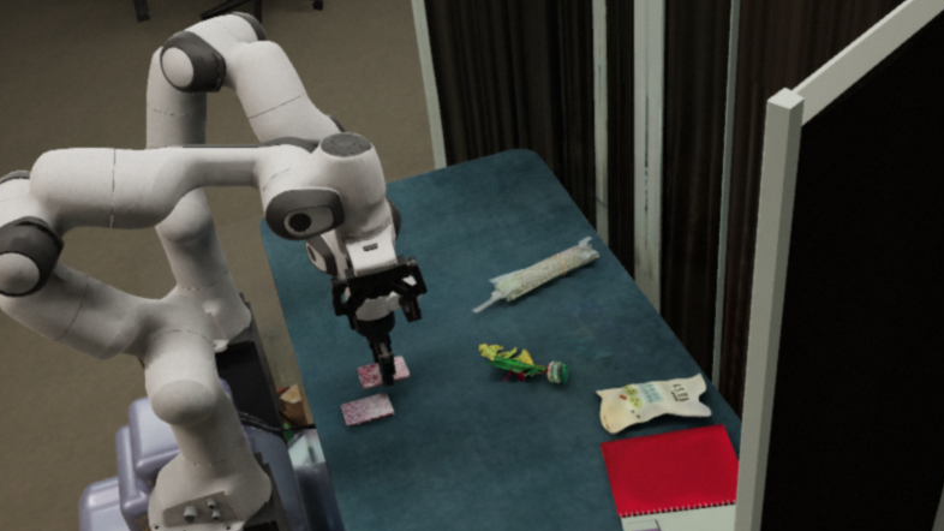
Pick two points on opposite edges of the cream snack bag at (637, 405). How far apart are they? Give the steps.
True size ~ 17.1 cm
Edge pixels: (600, 412), (700, 394)
Size in the image = sqrt((700 - 600)**2 + (412 - 394)**2) = 102 px
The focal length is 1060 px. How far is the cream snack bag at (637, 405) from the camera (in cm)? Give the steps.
Depth = focal length * true size / size in the image = 1060 * 17.1 / 102 = 177.7 cm
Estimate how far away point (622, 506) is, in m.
1.711
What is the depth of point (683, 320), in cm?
236.7
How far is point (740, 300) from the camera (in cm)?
174.3
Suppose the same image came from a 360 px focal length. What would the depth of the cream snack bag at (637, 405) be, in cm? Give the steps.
Depth = focal length * true size / size in the image = 360 * 17.1 / 102 = 60.4 cm
